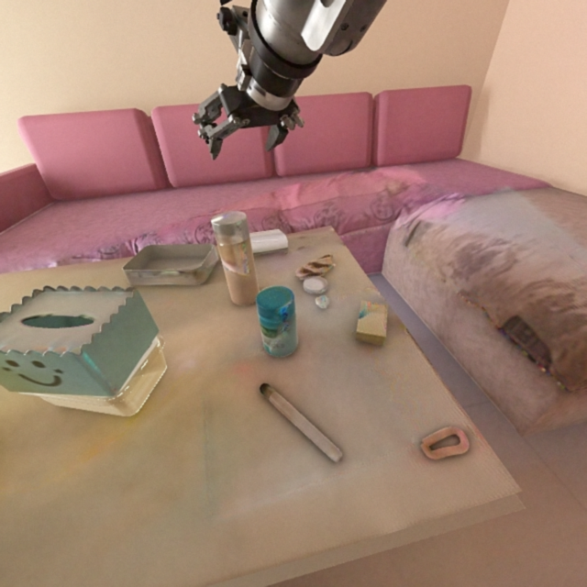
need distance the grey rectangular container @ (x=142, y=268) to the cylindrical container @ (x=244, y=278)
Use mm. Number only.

378

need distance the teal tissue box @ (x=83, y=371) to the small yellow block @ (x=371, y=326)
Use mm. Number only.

424

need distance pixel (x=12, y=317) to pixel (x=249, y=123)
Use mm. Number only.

407

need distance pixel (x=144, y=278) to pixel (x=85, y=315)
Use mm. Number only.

326

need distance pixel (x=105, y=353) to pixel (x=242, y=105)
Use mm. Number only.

332

